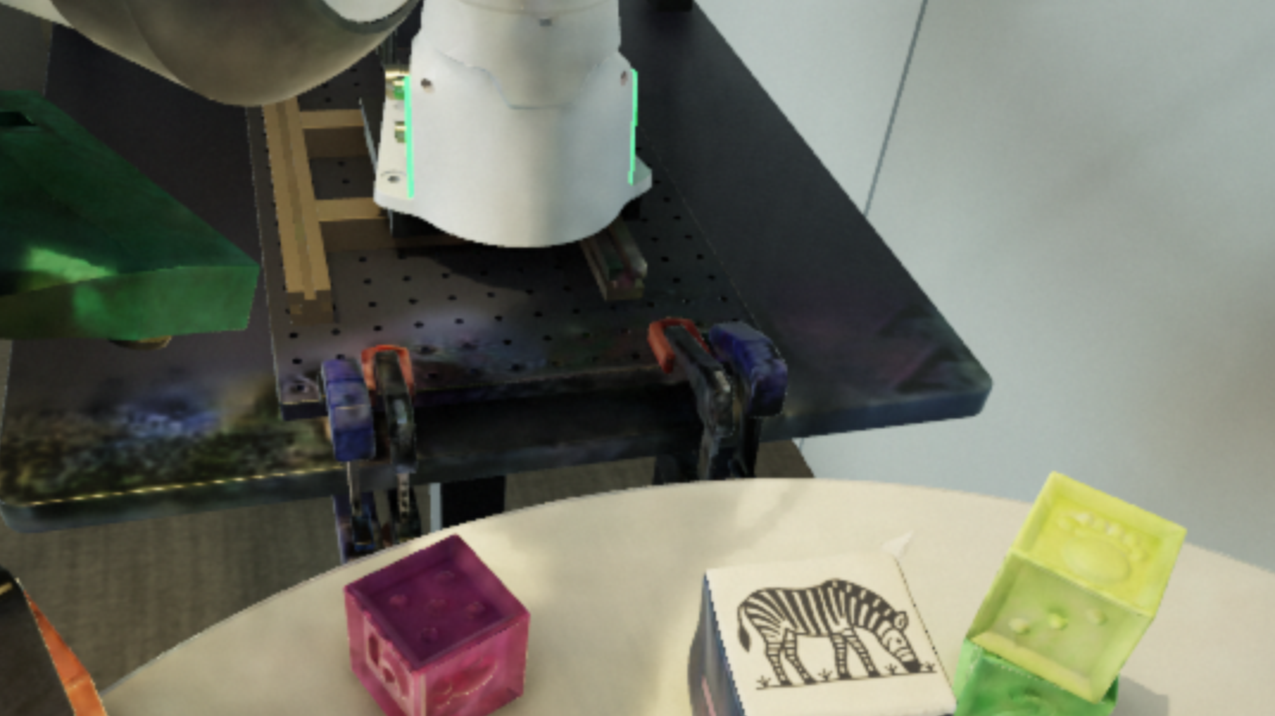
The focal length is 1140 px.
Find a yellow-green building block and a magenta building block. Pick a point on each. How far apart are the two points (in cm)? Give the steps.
Yellow-green building block: pixel (1073, 617), depth ≈ 42.7 cm
Magenta building block: pixel (422, 664), depth ≈ 42.9 cm
Gap across the image ≈ 24.5 cm
Depth gap = 42.9 - 42.7 = 0.2 cm
Total distance = √(gap across the image² + depth gap²) = √(24.5² + 0.2²) = 24.5 cm
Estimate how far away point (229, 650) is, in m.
0.492
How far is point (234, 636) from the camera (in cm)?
49.8
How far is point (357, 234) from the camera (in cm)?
75.5
